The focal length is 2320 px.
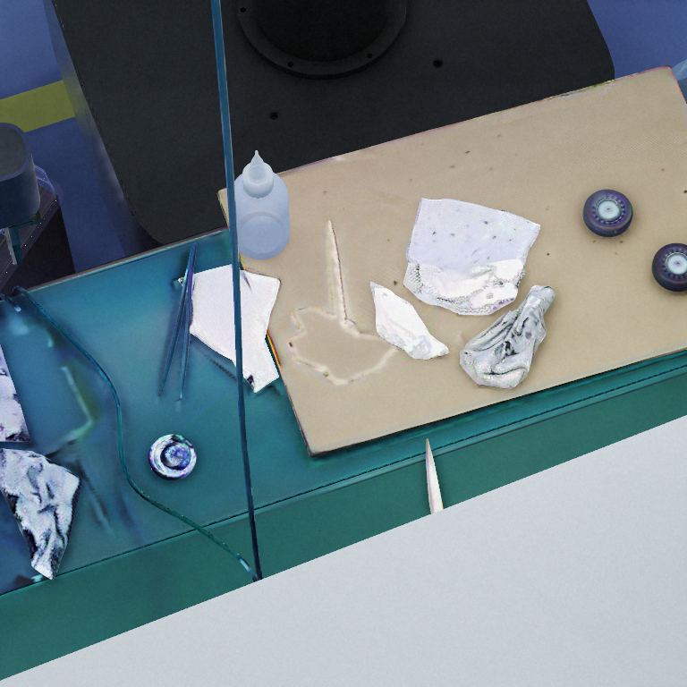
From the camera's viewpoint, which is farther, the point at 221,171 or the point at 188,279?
the point at 221,171

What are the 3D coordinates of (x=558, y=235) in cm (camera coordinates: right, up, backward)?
(18.8, 9.4, -202.5)

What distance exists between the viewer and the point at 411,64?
261.4 cm

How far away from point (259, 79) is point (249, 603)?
1.38 m

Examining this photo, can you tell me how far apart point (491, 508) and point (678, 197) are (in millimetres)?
775

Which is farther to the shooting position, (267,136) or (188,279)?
(267,136)

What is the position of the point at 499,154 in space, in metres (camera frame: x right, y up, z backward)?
(0.139, 0.168, -2.057)

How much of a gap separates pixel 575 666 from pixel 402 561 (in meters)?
0.11

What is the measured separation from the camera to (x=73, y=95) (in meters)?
2.79

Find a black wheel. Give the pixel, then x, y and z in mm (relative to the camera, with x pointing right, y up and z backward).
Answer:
[610, 222], at (232, 105, -2014)

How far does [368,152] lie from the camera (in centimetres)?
205.6

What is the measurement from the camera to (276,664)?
1291 millimetres

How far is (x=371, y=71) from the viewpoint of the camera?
8.566ft

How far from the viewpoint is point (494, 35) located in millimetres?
2630

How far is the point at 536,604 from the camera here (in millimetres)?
1305

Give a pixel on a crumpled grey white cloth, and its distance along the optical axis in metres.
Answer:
[504,357], 1.968 metres

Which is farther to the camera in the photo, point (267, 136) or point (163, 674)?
point (267, 136)

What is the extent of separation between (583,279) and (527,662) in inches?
29.95

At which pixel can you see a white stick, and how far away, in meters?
[437,506], 1.923 meters

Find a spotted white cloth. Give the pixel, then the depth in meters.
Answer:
(453, 228), 2.023 meters

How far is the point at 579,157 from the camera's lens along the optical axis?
2056 mm
